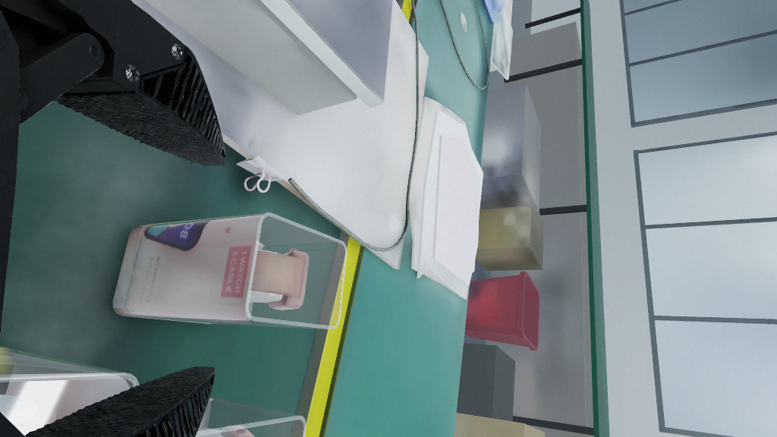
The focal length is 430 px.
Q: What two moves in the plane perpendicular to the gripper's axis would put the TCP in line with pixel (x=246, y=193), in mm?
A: 81 mm left and 68 mm up
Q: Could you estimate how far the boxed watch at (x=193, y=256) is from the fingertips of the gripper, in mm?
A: 86 mm
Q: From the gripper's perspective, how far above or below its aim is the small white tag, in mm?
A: 90 mm up
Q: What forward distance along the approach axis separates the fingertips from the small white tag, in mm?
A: 177 mm
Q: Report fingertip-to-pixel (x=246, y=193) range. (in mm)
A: 228 mm
